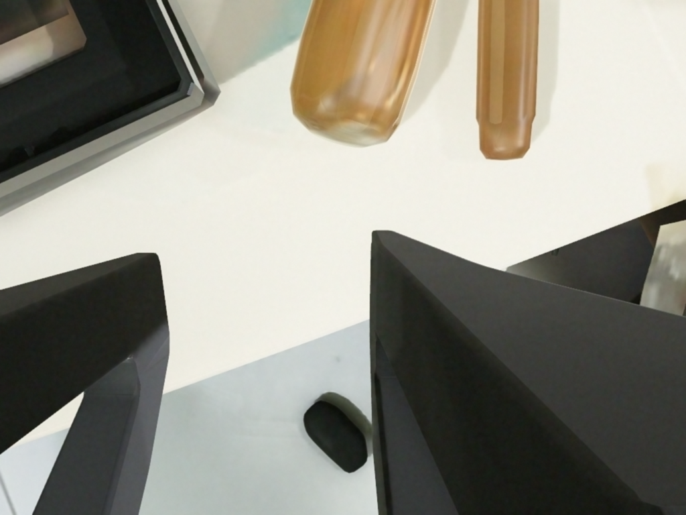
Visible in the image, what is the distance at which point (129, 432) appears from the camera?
80 millimetres

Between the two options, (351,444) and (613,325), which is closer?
(613,325)

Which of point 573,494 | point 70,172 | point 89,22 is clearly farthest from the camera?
point 70,172

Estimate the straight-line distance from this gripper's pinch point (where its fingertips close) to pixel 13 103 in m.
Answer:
0.069

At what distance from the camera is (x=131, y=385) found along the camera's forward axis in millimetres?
83

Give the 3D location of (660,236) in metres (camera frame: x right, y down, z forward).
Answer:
(0.083, -0.005, 0.196)

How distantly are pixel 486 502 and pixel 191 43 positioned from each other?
0.471ft

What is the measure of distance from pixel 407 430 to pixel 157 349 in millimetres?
33

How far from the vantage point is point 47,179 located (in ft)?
0.554

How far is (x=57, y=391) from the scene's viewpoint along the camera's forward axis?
0.062 metres

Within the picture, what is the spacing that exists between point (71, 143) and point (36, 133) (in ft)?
0.042

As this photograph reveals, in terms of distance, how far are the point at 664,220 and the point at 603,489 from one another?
376 millimetres

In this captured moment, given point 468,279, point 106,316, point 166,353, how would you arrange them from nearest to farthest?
point 468,279
point 106,316
point 166,353

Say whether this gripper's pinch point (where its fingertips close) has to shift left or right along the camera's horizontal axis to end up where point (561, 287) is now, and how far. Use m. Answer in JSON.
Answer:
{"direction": "right", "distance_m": 0.023}

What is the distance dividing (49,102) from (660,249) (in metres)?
0.153

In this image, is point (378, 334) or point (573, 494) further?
point (378, 334)

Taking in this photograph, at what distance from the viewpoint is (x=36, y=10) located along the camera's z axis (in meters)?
0.141

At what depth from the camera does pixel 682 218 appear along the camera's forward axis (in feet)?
1.134

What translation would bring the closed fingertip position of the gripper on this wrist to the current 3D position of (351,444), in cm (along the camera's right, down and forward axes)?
(1.9, 21.8, 79.8)

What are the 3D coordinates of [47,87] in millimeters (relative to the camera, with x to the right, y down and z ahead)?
(-52, -30, 133)

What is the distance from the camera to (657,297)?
20.6 centimetres

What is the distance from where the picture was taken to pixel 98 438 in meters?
0.080

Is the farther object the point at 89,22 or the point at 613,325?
the point at 89,22

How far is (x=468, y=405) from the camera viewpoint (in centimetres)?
3.4

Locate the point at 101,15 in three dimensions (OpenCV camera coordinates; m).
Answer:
(-0.043, -0.043, 0.133)

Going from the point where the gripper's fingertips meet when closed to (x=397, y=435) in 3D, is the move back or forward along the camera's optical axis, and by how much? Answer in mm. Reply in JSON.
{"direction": "back", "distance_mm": 18}
